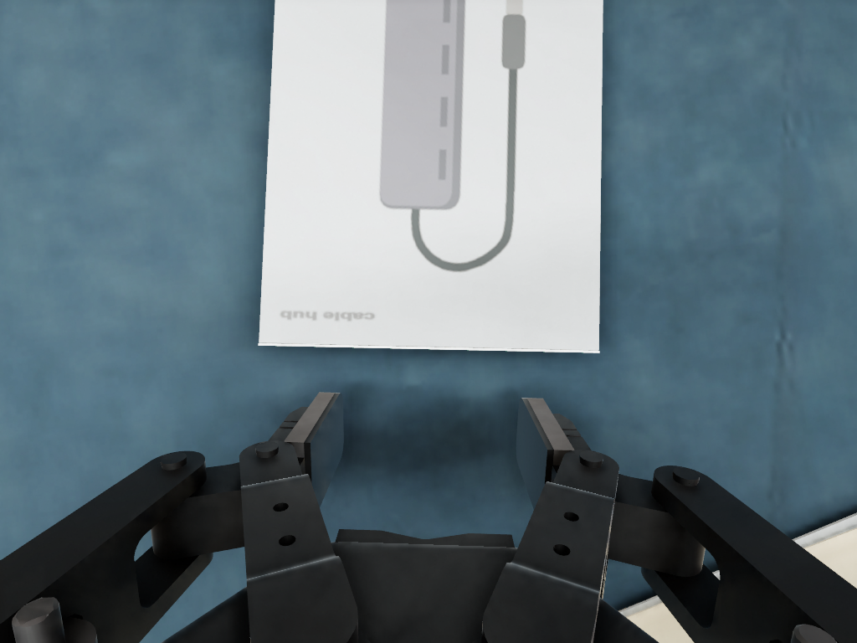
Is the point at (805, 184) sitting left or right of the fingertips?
right
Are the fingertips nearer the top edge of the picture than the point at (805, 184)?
no
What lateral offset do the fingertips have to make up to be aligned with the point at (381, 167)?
left by 1.7 cm
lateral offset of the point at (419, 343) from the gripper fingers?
left by 0.3 cm
